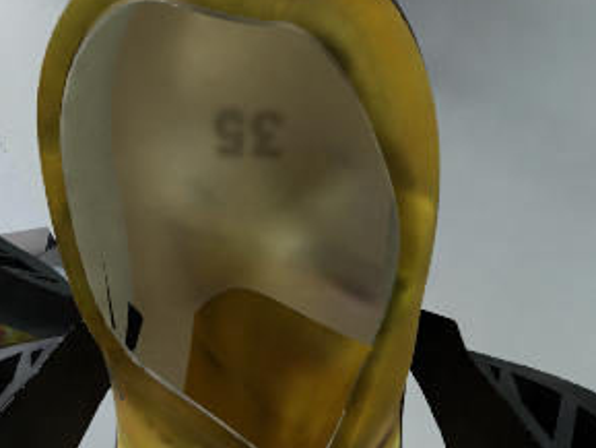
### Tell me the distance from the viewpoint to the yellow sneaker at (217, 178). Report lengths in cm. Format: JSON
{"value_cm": 10.6}

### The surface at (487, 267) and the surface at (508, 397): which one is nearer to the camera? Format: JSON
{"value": "surface at (508, 397)"}

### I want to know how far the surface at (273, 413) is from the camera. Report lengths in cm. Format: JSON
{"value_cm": 7.9}

